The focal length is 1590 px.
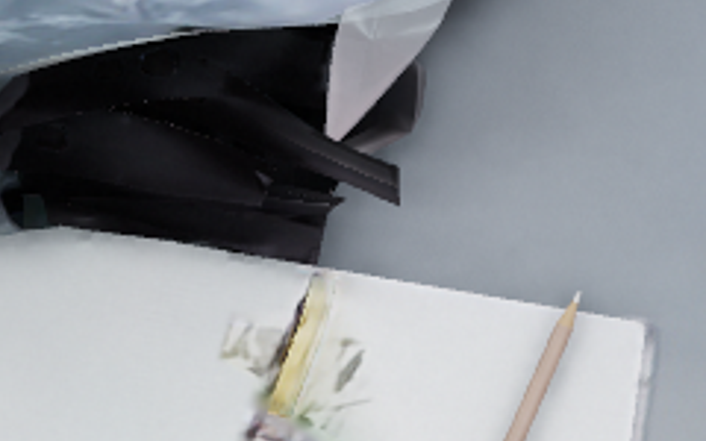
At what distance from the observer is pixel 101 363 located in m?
0.698

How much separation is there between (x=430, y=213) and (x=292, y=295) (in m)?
0.073

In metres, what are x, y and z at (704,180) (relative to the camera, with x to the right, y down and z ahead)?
(0.153, -0.017, 0.709)

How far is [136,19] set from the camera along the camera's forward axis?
638 mm

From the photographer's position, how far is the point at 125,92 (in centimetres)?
66.4

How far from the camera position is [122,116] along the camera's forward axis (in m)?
0.685

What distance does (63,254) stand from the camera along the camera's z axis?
0.727 m

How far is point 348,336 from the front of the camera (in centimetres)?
69.0

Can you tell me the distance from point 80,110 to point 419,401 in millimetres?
189

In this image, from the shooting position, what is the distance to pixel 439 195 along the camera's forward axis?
72.2 centimetres

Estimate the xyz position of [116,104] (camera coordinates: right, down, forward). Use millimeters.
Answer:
(-100, -49, 665)

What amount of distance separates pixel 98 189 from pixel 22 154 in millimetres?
37

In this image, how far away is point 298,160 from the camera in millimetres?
678

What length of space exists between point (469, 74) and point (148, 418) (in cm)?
22.0
